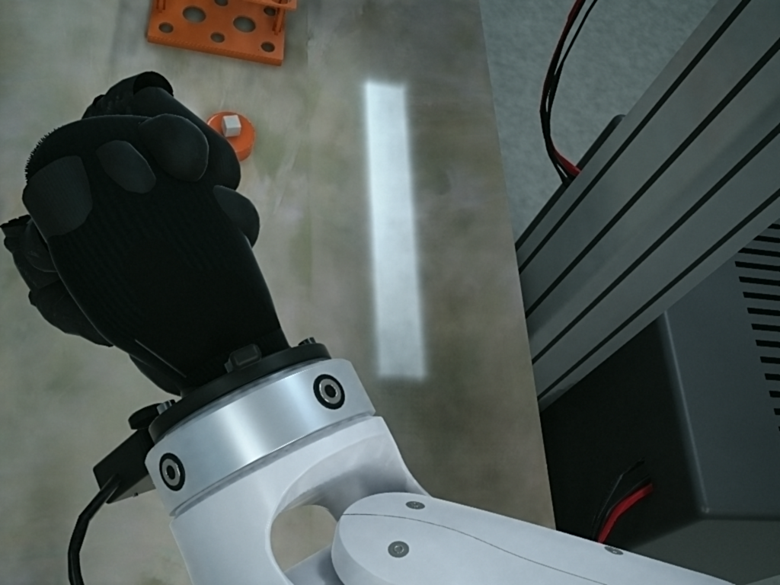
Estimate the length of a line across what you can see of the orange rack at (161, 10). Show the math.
Physical span ≈ 9.7 cm
Opposite edges: (151, 8), (284, 32)
Apparent span = √((284 − 151)² + (32 − 8)²) = 135 px
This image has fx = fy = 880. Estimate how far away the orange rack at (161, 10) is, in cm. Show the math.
Depth = focal length × physical span ÷ apparent span = 880 × 9.7 ÷ 135 = 63.2 cm
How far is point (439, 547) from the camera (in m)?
0.27
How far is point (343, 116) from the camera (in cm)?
65.0
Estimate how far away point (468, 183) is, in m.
0.65
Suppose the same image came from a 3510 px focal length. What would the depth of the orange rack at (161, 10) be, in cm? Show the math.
Depth = focal length × physical span ÷ apparent span = 3510 × 9.7 ÷ 135 = 252.2 cm
